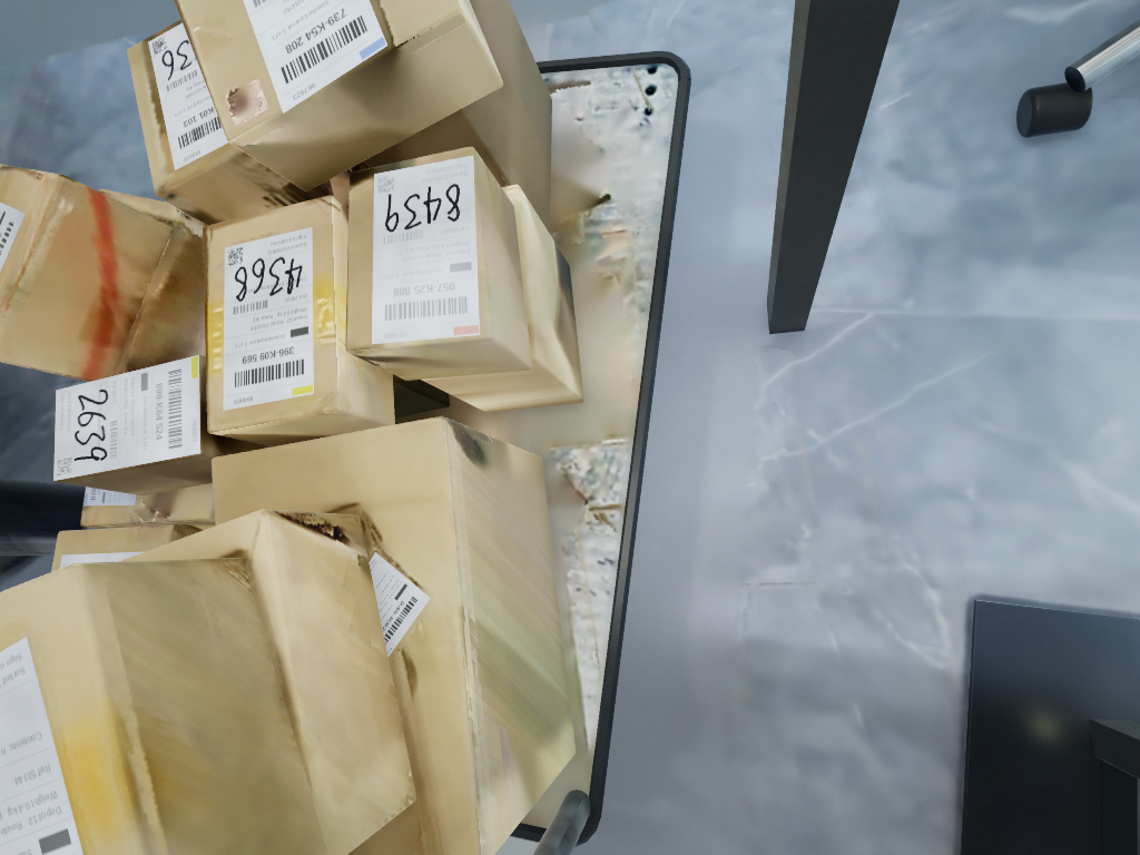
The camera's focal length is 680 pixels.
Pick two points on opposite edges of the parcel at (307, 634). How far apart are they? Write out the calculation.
Actual size ≈ 20.1 cm
Edges: (226, 522), (414, 783)
Apparent size = √((414 - 226)² + (783 - 522)²) = 322 px
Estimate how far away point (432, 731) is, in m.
0.434
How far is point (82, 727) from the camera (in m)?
0.265
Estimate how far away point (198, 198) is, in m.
0.540
